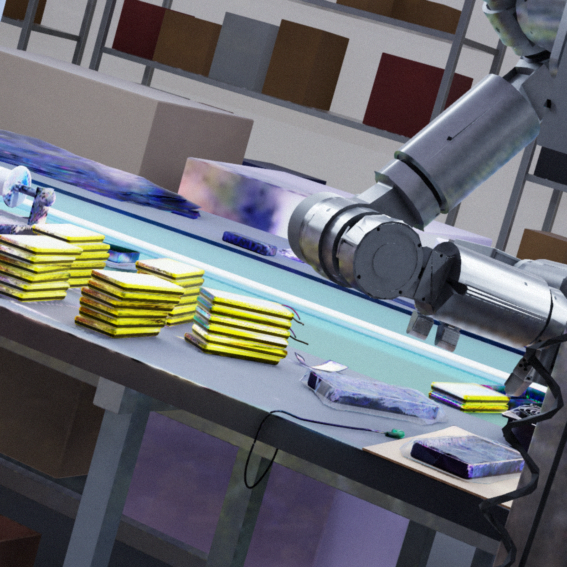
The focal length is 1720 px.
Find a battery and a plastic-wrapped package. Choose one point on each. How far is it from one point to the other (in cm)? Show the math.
Battery: at (225, 303), depth ≈ 213.0 cm
Plastic-wrapped package: at (332, 383), depth ≈ 204.7 cm
Gap in the image plane ≈ 16.1 cm
Depth gap = 213.0 - 204.7 = 8.3 cm
Straight-line distance = sqrt(gap in the image plane^2 + depth gap^2) = sqrt(16.1^2 + 8.3^2) = 18.1 cm
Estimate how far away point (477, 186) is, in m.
1.647
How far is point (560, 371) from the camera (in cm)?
134.7
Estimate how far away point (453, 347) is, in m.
2.019
